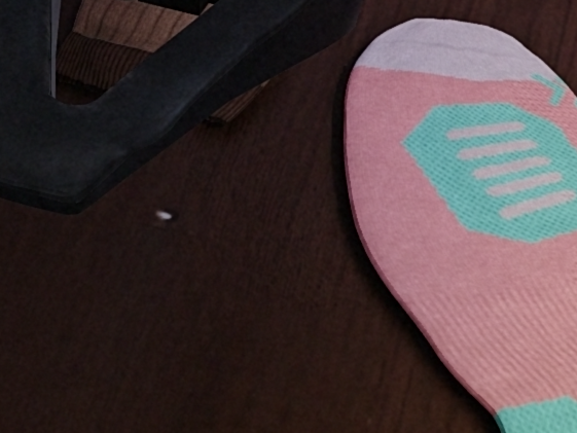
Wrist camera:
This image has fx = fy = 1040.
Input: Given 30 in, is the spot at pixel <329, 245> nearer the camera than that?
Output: Yes.
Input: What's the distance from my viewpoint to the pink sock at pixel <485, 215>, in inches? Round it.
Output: Around 13 in.
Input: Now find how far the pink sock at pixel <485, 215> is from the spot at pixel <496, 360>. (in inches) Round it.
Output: Around 2 in.
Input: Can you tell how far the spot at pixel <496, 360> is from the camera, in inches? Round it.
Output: Around 12 in.
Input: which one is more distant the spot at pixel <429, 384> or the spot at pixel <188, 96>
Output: The spot at pixel <429, 384>.
